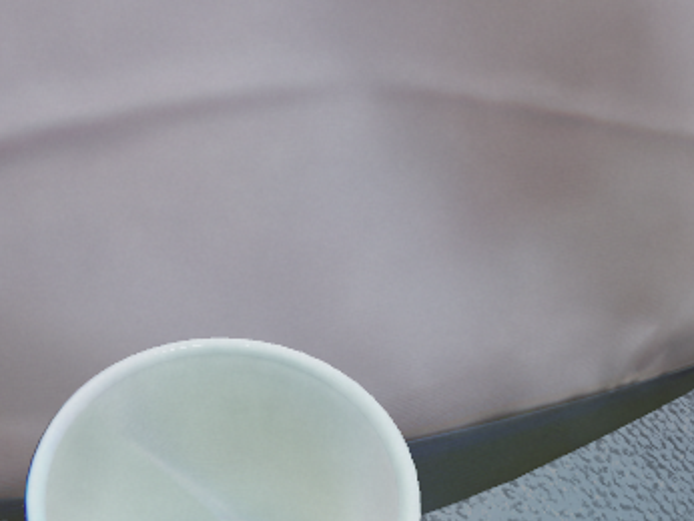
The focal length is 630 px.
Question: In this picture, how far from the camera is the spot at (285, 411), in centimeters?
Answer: 15.6 cm

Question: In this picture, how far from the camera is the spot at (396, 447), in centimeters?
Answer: 13.0 cm

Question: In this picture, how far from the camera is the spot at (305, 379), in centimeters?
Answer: 14.7 cm

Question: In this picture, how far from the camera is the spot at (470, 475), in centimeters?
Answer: 28.5 cm

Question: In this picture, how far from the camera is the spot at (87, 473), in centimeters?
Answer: 13.3 cm

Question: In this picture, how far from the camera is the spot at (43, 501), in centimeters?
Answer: 10.6 cm

